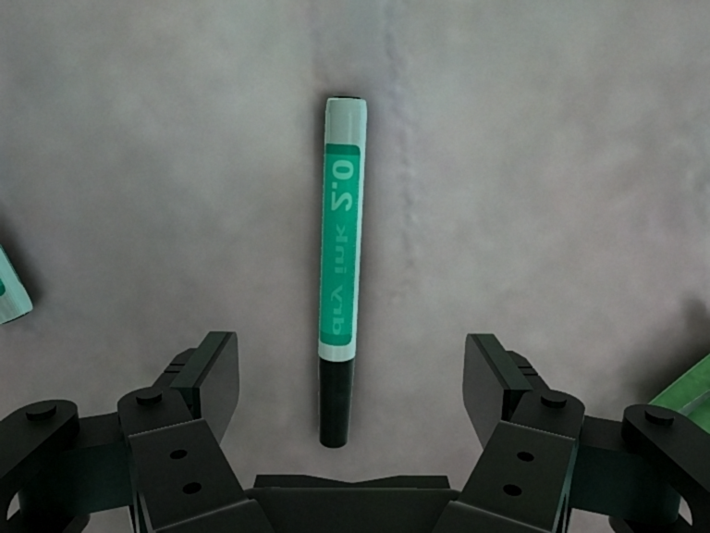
distance the surface at x=345, y=130 to the marker pen near x=339, y=138: 0.4 cm
the surface at x=539, y=471 distance from lens: 7.8 cm
the marker pen near x=339, y=138 depth value: 21.0 cm
